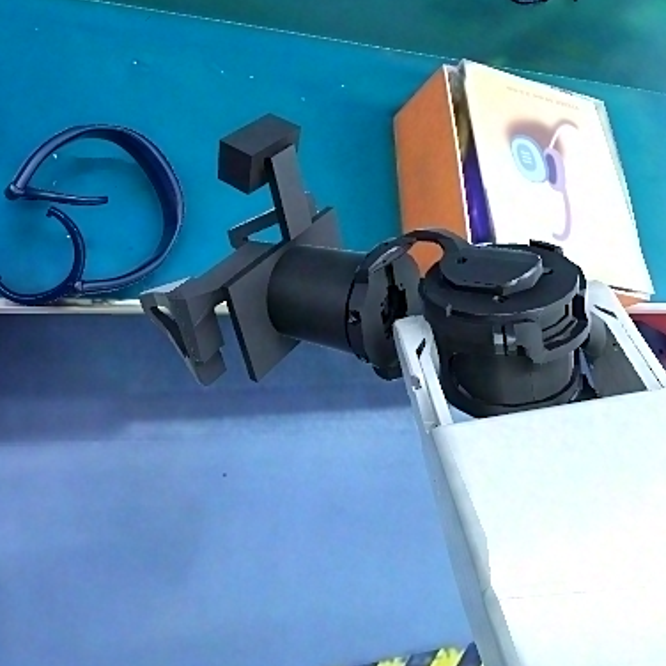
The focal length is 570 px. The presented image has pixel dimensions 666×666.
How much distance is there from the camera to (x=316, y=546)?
1313mm

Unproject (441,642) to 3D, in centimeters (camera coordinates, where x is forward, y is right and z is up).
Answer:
(139.6, 21.2, -65.9)

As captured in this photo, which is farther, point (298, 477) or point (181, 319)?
point (298, 477)

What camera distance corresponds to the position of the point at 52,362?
44.68 inches

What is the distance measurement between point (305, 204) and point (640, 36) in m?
0.94

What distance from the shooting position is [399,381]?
59.83 inches

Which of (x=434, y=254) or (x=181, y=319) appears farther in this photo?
(x=434, y=254)

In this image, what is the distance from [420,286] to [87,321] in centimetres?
108.3

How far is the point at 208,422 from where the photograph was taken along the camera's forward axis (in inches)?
49.77

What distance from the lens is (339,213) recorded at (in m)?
0.63

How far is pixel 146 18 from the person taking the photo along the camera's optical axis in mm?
577

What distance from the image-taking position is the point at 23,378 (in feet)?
3.61

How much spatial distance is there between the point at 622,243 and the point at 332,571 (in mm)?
953

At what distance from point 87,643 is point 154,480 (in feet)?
1.00

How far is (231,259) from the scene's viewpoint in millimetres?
330

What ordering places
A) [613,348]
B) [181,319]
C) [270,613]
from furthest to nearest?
1. [270,613]
2. [181,319]
3. [613,348]

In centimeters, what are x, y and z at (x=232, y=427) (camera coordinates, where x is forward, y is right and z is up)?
(128.8, -23.5, -20.7)
